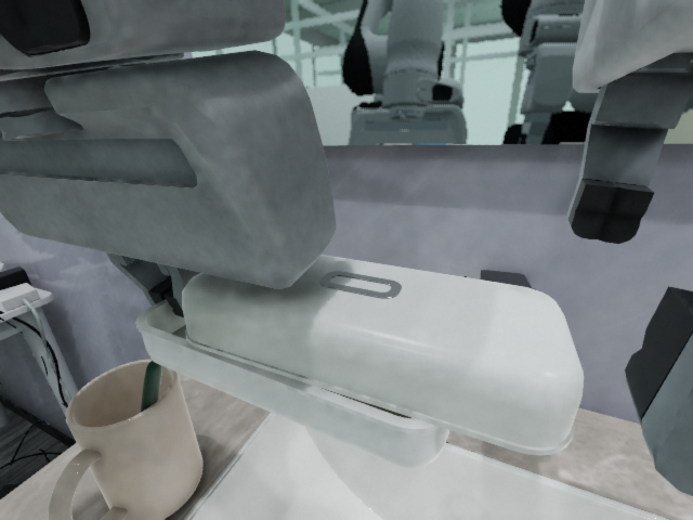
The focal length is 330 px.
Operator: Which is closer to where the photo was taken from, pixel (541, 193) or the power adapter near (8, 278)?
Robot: pixel (541, 193)
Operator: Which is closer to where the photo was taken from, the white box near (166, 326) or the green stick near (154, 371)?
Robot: white box
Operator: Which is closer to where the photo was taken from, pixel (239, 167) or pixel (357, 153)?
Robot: pixel (239, 167)
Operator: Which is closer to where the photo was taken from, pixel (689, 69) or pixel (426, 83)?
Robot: pixel (689, 69)
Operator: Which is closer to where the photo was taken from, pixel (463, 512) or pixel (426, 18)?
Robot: pixel (426, 18)
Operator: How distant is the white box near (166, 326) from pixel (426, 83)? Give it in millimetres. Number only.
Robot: 290
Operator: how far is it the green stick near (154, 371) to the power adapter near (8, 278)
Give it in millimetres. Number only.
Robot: 879
